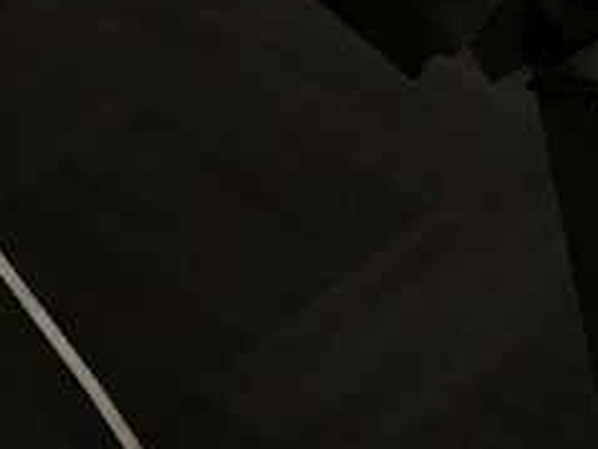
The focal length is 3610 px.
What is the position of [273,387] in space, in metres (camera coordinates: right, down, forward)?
(-0.013, 0.086, 1.905)

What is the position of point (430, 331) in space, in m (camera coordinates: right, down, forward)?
(0.069, 0.057, 1.912)

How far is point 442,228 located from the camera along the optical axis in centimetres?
197.0

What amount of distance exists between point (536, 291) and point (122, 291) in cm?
23.3

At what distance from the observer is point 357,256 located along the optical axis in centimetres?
196.7

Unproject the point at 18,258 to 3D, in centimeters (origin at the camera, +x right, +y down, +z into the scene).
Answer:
(-15.6, 1.9, 202.4)

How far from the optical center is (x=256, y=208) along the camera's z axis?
2014 millimetres

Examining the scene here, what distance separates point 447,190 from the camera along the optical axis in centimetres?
199.2

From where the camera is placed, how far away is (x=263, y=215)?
2.008 m

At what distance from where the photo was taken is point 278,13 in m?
2.138

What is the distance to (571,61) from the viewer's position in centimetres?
85.4

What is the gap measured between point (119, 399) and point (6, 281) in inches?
3.99

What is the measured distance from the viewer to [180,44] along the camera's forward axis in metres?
2.136

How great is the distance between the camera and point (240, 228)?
78.89 inches
